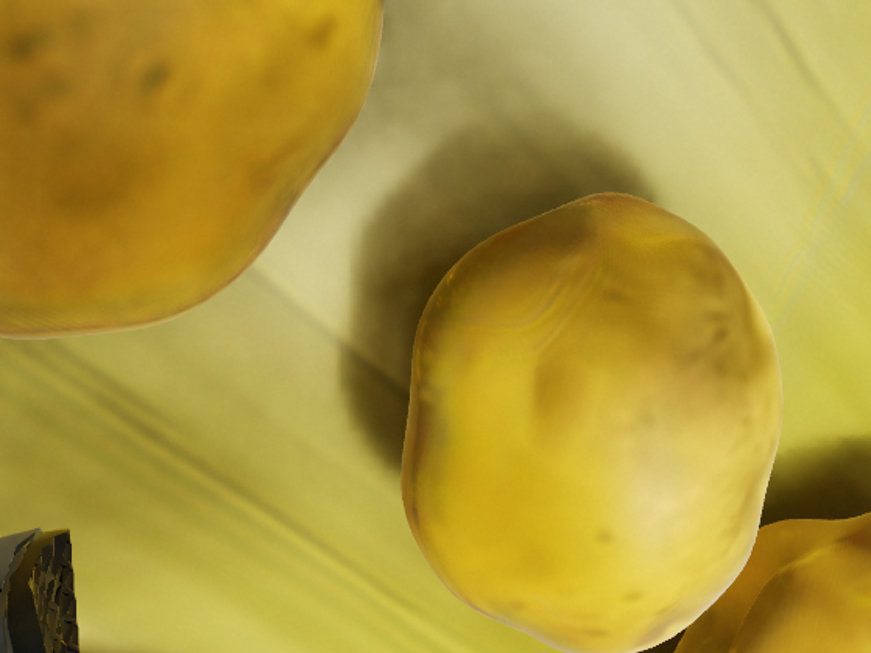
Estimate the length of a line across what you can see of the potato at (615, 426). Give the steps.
Real span ≈ 6.2 cm
Edges: (408, 406), (778, 442)
Span in pixels = √((778 - 408)² + (442 - 406)²) = 372 px
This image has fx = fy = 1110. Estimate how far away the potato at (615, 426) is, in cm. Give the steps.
Distance from the camera = focal length · real span / span in pixels = 1110 · 6.2 / 372 = 18.5 cm
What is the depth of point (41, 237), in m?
0.131
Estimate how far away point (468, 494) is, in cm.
18.6
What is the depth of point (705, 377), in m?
0.170
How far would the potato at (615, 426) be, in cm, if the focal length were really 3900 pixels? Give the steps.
Distance from the camera = focal length · real span / span in pixels = 3900 · 6.2 / 372 = 65.0 cm
